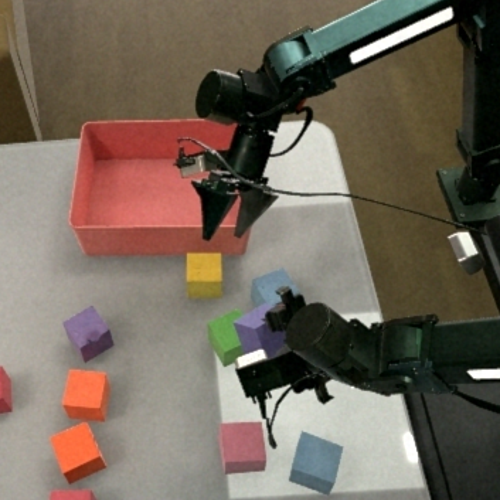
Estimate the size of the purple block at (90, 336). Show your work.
True span: about 7.9 cm
Endpoints: (77, 314), (100, 353)
Span in pixels = sqrt((100 - 77)^2 + (353 - 314)^2) = 45 px
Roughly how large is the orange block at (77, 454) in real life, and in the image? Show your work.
True span: about 7.7 cm
Endpoints: (66, 429), (87, 475)
Span in pixels = sqrt((87 - 66)^2 + (475 - 429)^2) = 51 px
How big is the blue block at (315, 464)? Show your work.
True span: about 7.9 cm
Endpoints: (307, 488), (324, 439)
Span in pixels = sqrt((324 - 307)^2 + (488 - 439)^2) = 52 px
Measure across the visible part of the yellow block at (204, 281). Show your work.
True span: about 8.0 cm
Endpoints: (204, 253), (204, 298)
Span in pixels = 298 - 253 = 45 px
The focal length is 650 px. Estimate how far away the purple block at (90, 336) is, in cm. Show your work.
Distance = focal length * true span / span in pixels = 650 * 7.9 / 45 = 114.1 cm
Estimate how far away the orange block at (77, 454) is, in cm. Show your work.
Distance = focal length * true span / span in pixels = 650 * 7.7 / 51 = 98.1 cm
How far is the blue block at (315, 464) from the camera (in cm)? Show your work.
Distance = focal length * true span / span in pixels = 650 * 7.9 / 52 = 98.8 cm
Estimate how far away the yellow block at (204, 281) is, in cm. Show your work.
Distance = focal length * true span / span in pixels = 650 * 8.0 / 45 = 115.6 cm
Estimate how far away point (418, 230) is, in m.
2.103
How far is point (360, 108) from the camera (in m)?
2.414
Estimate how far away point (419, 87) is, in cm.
245.3
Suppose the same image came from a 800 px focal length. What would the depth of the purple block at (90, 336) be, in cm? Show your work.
Distance = focal length * true span / span in pixels = 800 * 7.9 / 45 = 140.4 cm
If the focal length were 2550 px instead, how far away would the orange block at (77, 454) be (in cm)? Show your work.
Distance = focal length * true span / span in pixels = 2550 * 7.7 / 51 = 385.0 cm
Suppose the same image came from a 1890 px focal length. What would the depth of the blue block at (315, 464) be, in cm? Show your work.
Distance = focal length * true span / span in pixels = 1890 * 7.9 / 52 = 287.1 cm
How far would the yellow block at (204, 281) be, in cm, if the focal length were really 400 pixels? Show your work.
Distance = focal length * true span / span in pixels = 400 * 8.0 / 45 = 71.1 cm
